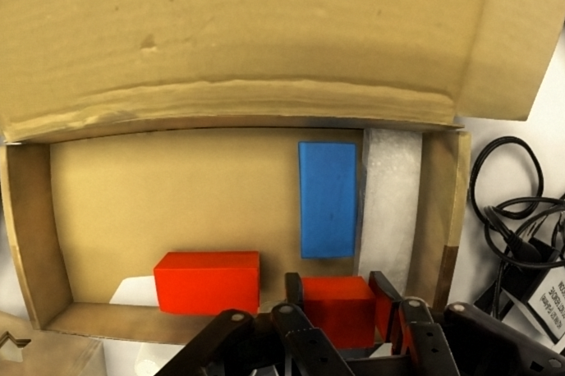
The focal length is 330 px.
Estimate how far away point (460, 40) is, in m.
0.115
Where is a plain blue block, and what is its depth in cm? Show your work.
Pixel: (325, 224)
Edge pixels: (327, 142), (327, 257)
Span in the image = 257 − 142 = 115 px
True span ≈ 6.0 cm
Depth = focal length × true span ÷ span in the image = 330 × 6.0 ÷ 115 = 17.2 cm
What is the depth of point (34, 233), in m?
0.170
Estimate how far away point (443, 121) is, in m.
0.147
